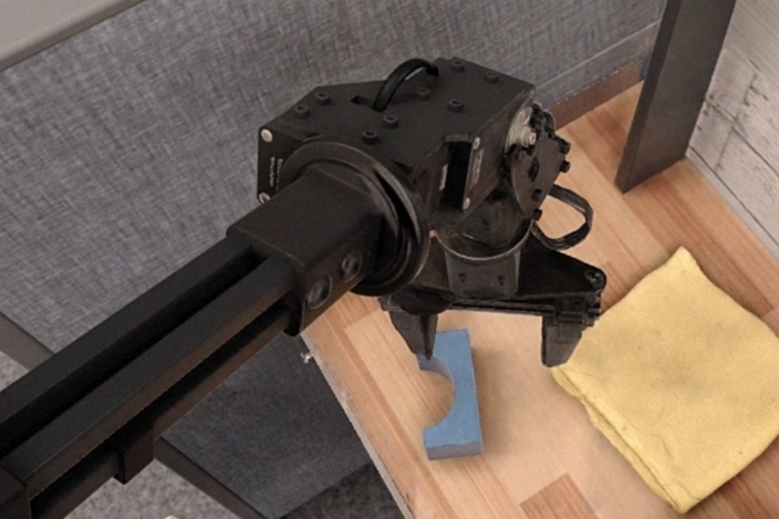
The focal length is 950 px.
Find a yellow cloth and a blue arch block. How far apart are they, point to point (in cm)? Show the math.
Yellow cloth: pixel (667, 374), depth ≈ 51.0 cm
Blue arch block: pixel (449, 352), depth ≈ 50.5 cm
Difference across the image ≈ 11.8 cm
Depth difference = 51.0 − 50.5 = 0.5 cm
Distance = √(difference across the image² + depth difference²) = √(11.8² + 0.5²) = 11.8 cm
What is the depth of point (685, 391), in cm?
50.5
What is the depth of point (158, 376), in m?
0.192
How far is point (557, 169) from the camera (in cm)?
35.8
